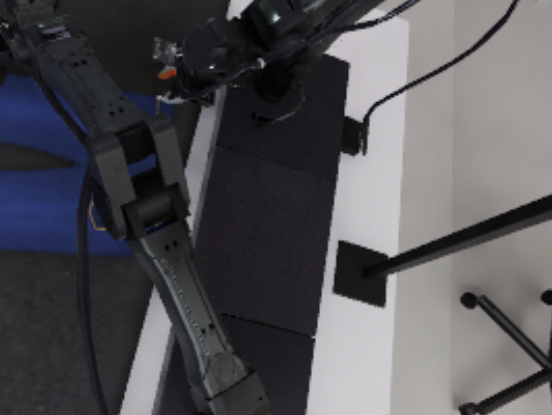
What distance is the surface at <131, 258> from the camera at?
[A] 13.6 in [B] 29.6 in [C] 64.0 in
-> B
Give me the range from the camera to the surface at <231, 108>.
[A] 17.6 in [B] 34.1 in
-> B
Camera-to-surface at <142, 121> range?
[A] 13.5 in [B] 19.8 in [C] 29.1 in
-> B
What's the camera depth reading for the surface at <534, 407>?
[A] 162.5 in [B] 74.1 in [C] 356.6 in [D] 33.8 in
-> B
